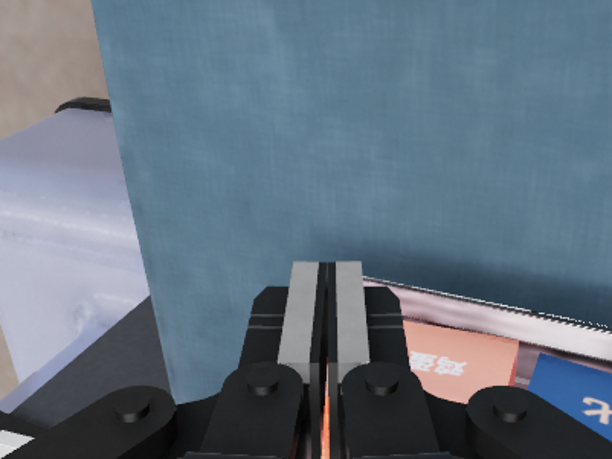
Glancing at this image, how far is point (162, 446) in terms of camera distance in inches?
4.28

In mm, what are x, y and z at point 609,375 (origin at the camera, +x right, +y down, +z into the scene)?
(105, 51, 262)

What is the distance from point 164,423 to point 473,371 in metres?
0.163

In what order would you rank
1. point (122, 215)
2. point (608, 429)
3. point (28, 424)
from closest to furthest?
point (608, 429) → point (28, 424) → point (122, 215)

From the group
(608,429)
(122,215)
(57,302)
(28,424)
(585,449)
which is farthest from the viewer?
(57,302)

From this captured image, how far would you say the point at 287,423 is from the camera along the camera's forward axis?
0.108m

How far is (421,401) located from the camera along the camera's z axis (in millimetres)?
111

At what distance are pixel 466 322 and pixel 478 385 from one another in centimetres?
2.6

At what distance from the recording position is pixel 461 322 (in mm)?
265

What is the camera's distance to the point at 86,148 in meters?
0.952

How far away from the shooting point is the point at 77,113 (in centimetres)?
107.4

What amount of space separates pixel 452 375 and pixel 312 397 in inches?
5.32

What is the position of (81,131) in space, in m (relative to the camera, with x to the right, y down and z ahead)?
(-0.285, -0.124, 1.006)

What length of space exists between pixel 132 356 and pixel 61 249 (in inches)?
16.85

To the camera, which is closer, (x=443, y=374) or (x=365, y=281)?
(x=443, y=374)

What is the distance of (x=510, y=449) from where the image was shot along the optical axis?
3.99 inches

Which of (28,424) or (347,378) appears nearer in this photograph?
(347,378)

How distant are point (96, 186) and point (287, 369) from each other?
792mm

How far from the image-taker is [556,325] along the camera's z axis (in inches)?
9.80

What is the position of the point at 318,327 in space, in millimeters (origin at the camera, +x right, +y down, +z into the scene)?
(2, 17, 131)

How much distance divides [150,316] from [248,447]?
48.0cm

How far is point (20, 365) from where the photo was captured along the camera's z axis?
42.54 inches

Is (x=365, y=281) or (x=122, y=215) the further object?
(x=122, y=215)
